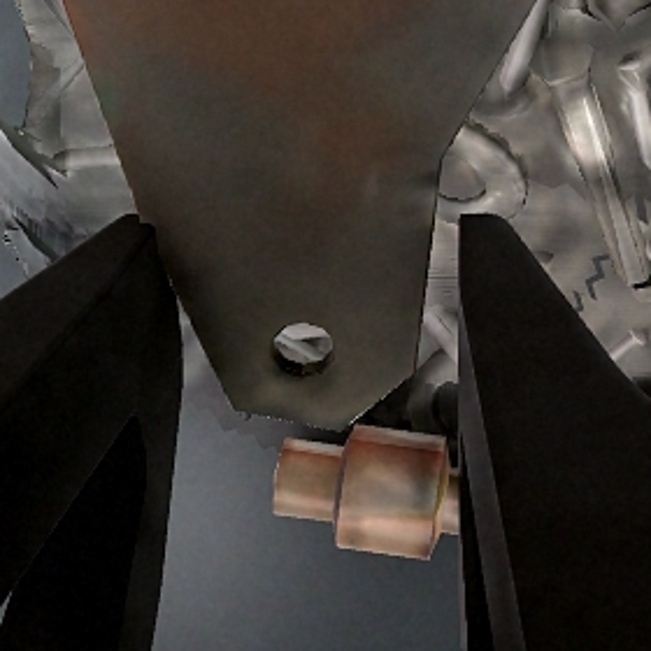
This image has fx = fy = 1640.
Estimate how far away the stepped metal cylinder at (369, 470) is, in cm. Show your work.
Physical span ≈ 1.4 cm
Opposite edges: (359, 550), (376, 427)
Span in pixels = √((376 − 359)² + (550 − 427)²) = 124 px
Distance = focal length × physical span / span in pixels = 1640 × 1.4 / 124 = 18.5 cm
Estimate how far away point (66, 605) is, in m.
0.099
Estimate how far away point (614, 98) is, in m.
0.159
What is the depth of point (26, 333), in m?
0.086
